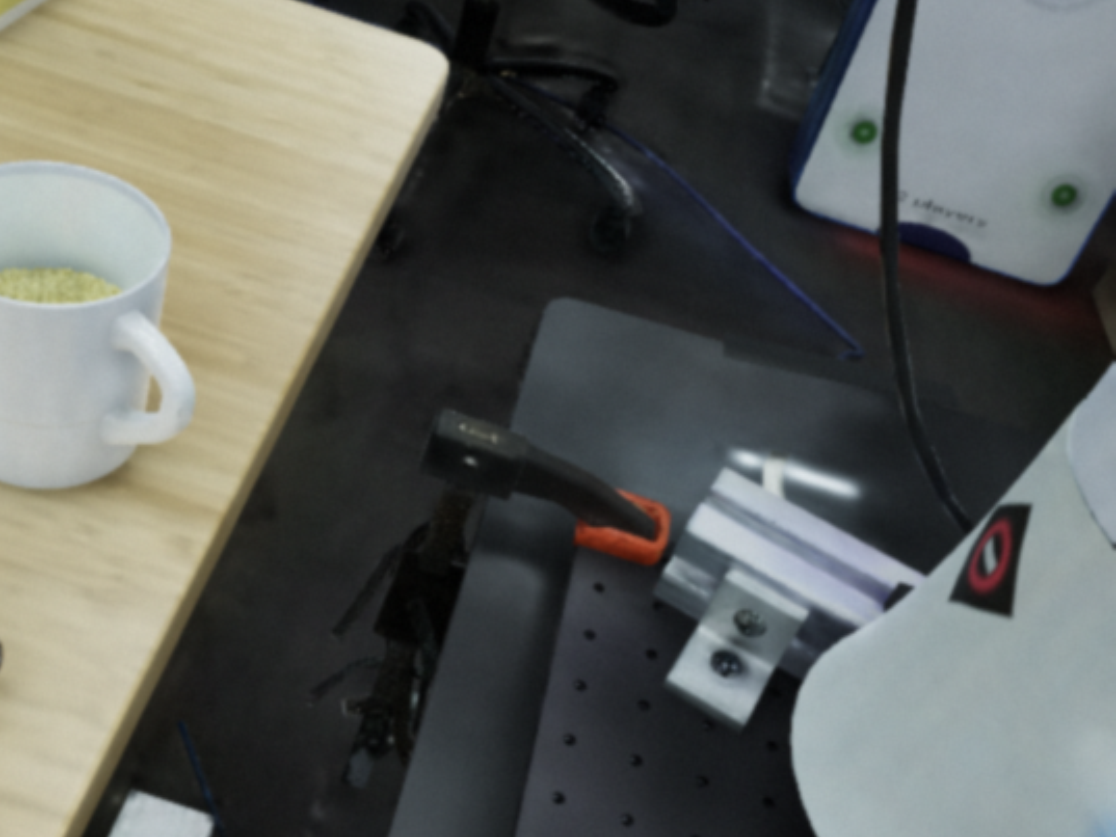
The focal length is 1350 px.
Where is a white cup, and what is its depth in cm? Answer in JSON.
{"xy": [52, 414], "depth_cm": 41.6}
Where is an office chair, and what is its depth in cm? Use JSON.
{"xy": [470, 71], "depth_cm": 193.4}
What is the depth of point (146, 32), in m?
0.660
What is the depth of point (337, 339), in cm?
167.9
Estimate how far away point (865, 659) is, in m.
0.421
